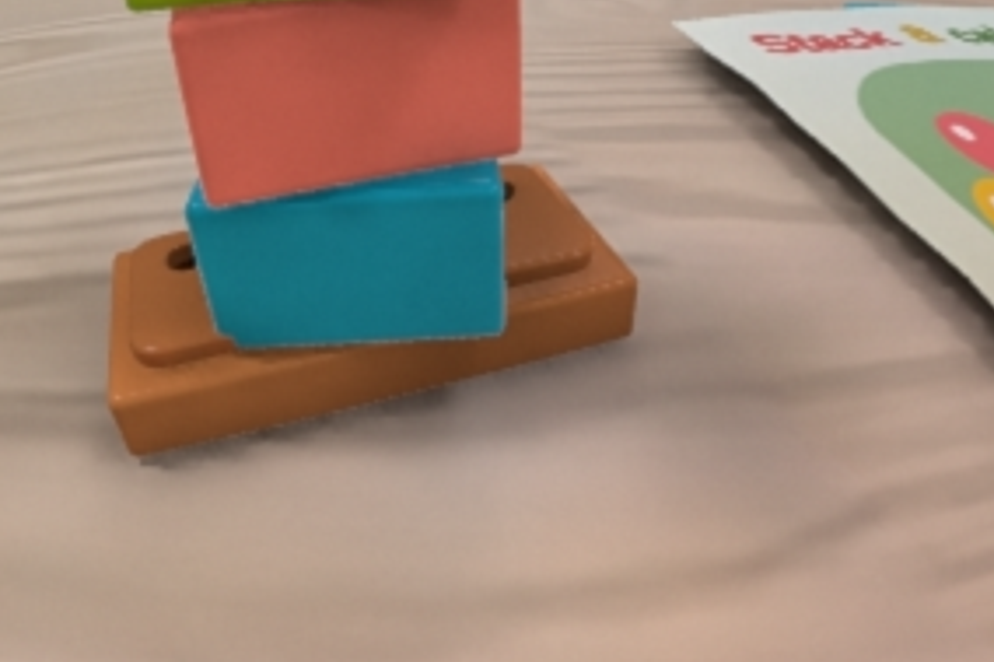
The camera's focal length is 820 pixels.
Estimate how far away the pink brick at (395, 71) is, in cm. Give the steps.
Real size: about 3.1 cm
Edge pixels: (186, 110), (521, 49)
Size in pixels = sqrt((521 - 186)^2 + (110 - 49)^2) = 341 px
Distance = focal length * real size / size in pixels = 820 * 3.1 / 341 = 7.5 cm
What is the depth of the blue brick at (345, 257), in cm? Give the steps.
Real size: about 3.1 cm
Edge pixels: (200, 268), (503, 246)
Size in pixels = sqrt((503 - 200)^2 + (268 - 246)^2) = 304 px
Distance = focal length * real size / size in pixels = 820 * 3.1 / 304 = 8.4 cm
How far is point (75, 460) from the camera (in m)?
0.091
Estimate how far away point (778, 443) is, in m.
0.087
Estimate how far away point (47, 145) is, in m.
0.165
